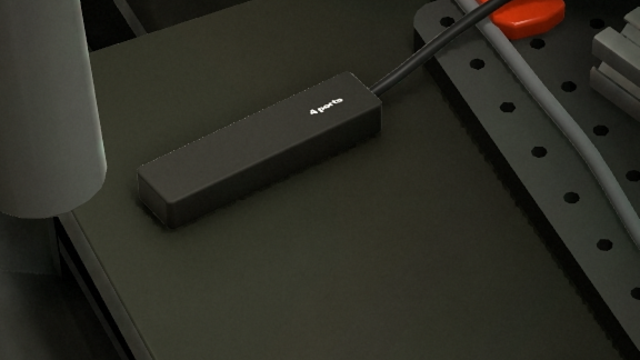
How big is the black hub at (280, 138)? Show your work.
True size ≈ 9.7 cm
Endpoints: (144, 203), (375, 94)
Apparent size = √((375 − 144)² + (203 − 94)²) = 255 px
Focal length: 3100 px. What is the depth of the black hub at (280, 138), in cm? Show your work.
Depth = focal length × true size / apparent size = 3100 × 9.7 / 255 = 117.9 cm
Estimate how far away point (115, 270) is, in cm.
112.2
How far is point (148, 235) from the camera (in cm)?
113.3
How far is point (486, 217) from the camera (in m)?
1.132
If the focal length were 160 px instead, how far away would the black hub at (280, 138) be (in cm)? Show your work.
Depth = focal length × true size / apparent size = 160 × 9.7 / 255 = 6.1 cm
